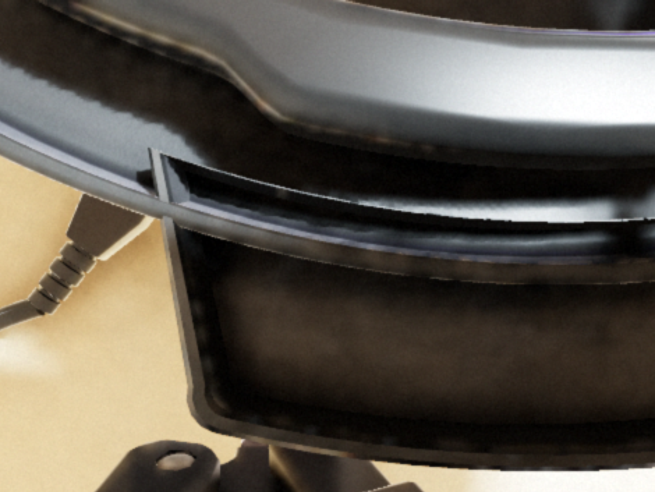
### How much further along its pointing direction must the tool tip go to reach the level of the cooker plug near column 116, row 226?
4.4 inches.

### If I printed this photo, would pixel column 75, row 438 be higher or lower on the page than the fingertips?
Lower.

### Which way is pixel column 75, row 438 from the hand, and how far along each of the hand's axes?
Left 5.5 inches, down 3.1 inches, forward 4.5 inches.

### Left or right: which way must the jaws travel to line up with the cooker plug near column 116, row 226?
Left.

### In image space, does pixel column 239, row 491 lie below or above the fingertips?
Below.

